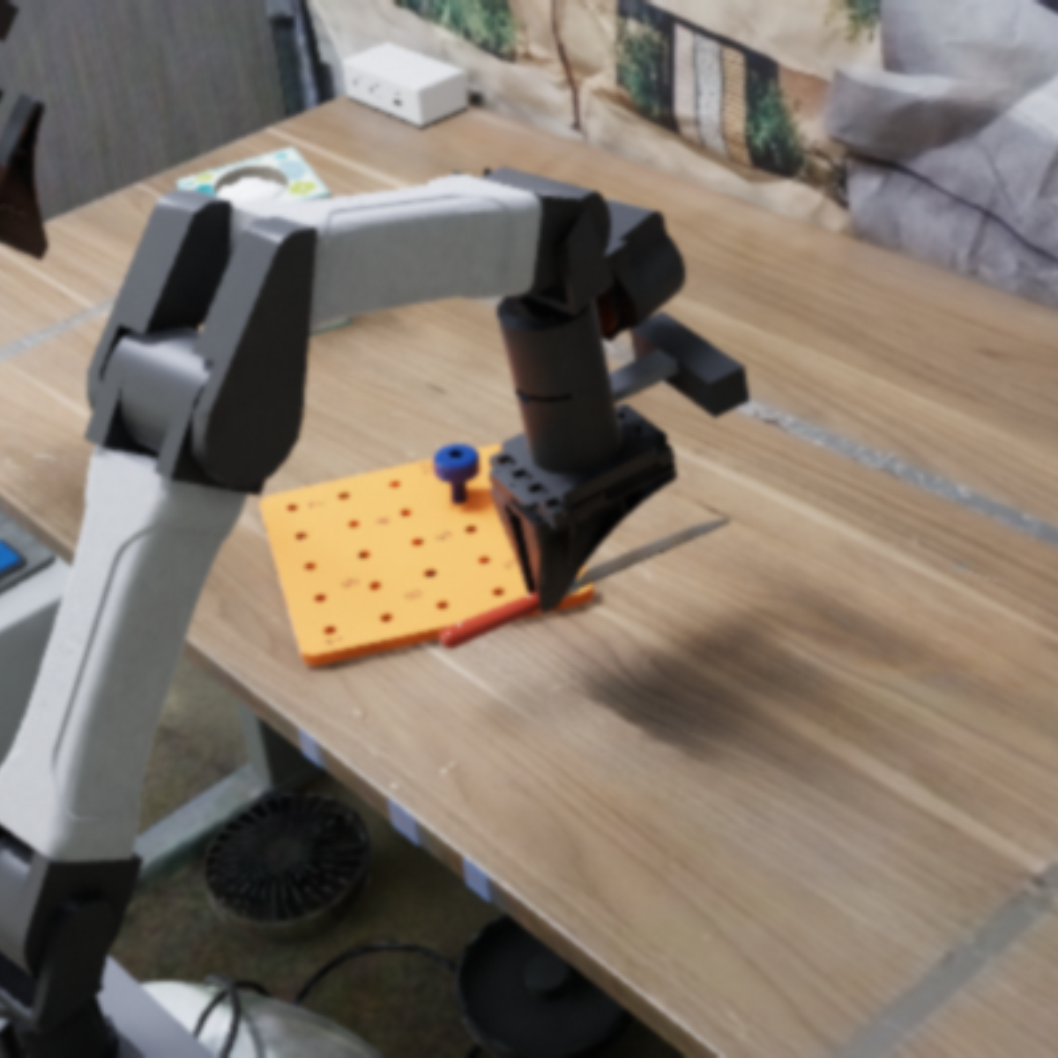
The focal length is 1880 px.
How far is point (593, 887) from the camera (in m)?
1.066
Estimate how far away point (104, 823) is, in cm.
91.8
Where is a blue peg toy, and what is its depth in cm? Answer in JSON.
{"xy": [456, 464], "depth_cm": 135.2}
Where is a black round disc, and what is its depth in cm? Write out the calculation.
Position in the image: (257, 858)
Edges: (214, 907), (367, 830)
Span in pixels = sqrt((367 - 214)^2 + (907 - 830)^2) = 171 px
Physical span ≈ 20.3 cm
Depth = focal length * physical span / span in pixels = 1880 * 20.3 / 171 = 223.2 cm
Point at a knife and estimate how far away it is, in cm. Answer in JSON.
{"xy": [601, 569], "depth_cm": 120.8}
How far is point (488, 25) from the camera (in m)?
1.918
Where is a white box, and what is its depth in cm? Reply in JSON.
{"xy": [395, 70], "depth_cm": 200.5}
